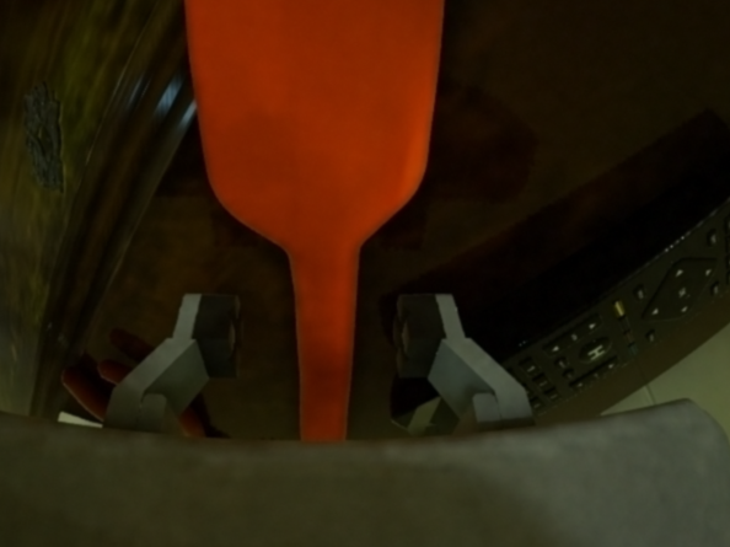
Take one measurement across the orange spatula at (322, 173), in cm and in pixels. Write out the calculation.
Physical size: about 5.3 cm
Edges: (207, 173), (423, 173)
Size in the image = 423 - 207 = 216 px
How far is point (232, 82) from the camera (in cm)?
9.0
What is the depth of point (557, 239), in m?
0.13
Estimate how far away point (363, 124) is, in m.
0.09
